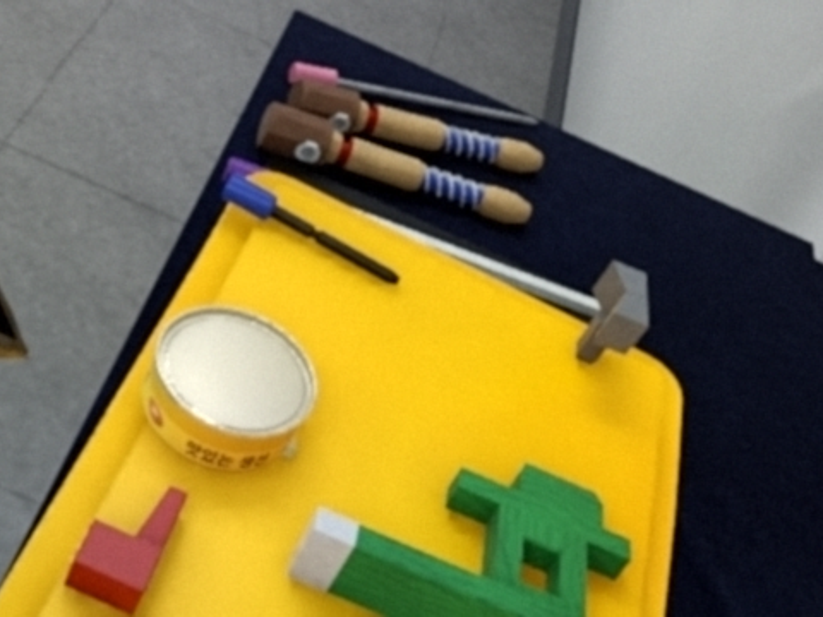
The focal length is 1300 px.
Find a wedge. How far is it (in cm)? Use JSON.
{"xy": [132, 559], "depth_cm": 50.1}
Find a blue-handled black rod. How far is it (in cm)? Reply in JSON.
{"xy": [249, 199], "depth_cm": 69.1}
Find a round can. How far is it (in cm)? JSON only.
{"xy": [225, 407], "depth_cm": 56.1}
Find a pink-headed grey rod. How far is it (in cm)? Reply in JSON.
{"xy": [297, 69], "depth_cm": 100.9}
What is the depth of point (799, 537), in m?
0.865
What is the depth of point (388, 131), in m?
0.993
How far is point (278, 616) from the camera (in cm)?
53.0
